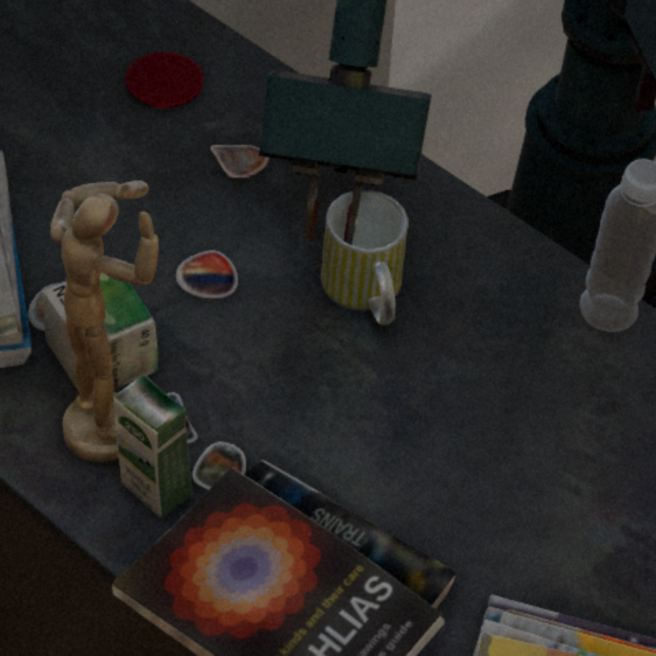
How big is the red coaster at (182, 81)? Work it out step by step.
Actual size: about 8.4 cm
Edge pixels: (125, 79), (203, 79)
Apparent size = 203 - 125 = 78 px
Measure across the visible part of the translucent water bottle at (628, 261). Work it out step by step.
Actual size: about 5.8 cm
Edge pixels: (593, 252), (651, 268)
Apparent size = sqrt((651 - 593)^2 + (268 - 252)^2) = 60 px
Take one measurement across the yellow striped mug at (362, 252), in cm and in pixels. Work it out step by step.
Actual size: about 11.8 cm
Edge pixels: (356, 309), (370, 190)
Apparent size = sqrt((370 - 356)^2 + (309 - 190)^2) = 120 px
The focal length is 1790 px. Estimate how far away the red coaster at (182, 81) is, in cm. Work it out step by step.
Depth = focal length * actual size / apparent size = 1790 * 8.4 / 78 = 192.8 cm
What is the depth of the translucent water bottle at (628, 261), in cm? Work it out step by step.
Depth = focal length * actual size / apparent size = 1790 * 5.8 / 60 = 173.0 cm
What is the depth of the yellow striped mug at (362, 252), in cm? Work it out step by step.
Depth = focal length * actual size / apparent size = 1790 * 11.8 / 120 = 176.0 cm
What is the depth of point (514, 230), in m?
1.85
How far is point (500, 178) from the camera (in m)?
2.93
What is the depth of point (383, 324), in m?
1.73
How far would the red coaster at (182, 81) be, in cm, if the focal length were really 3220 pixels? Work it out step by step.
Depth = focal length * actual size / apparent size = 3220 * 8.4 / 78 = 346.8 cm
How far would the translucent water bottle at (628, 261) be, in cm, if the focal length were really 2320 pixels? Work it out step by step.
Depth = focal length * actual size / apparent size = 2320 * 5.8 / 60 = 224.3 cm
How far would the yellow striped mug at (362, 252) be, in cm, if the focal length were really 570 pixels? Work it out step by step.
Depth = focal length * actual size / apparent size = 570 * 11.8 / 120 = 56.0 cm
